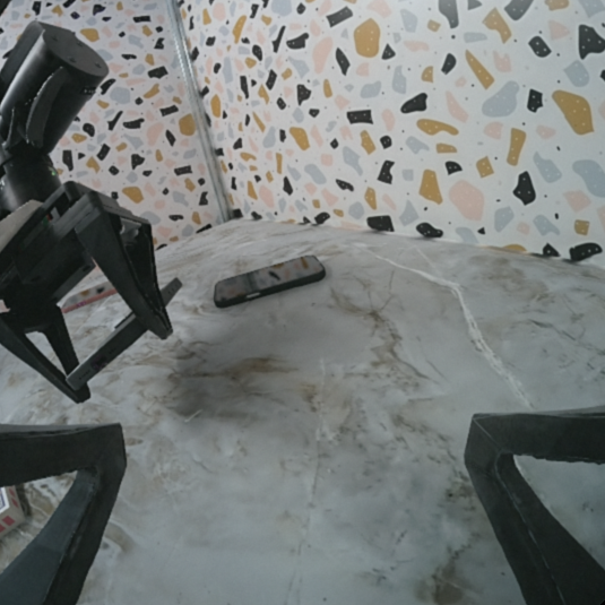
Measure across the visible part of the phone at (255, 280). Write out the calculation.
Physical span ≈ 14.6 cm
Edges: (216, 292), (318, 262)
Apparent span = √((318 - 216)² + (292 - 262)²) = 106 px
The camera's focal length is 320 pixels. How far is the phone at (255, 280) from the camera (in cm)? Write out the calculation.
Distance = focal length × physical span / apparent span = 320 × 14.6 / 106 = 44.1 cm
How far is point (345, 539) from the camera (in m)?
0.121
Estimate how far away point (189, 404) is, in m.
0.249
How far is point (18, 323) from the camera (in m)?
0.157
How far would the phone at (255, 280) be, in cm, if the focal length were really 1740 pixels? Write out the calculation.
Distance = focal length × physical span / apparent span = 1740 × 14.6 / 106 = 239.7 cm
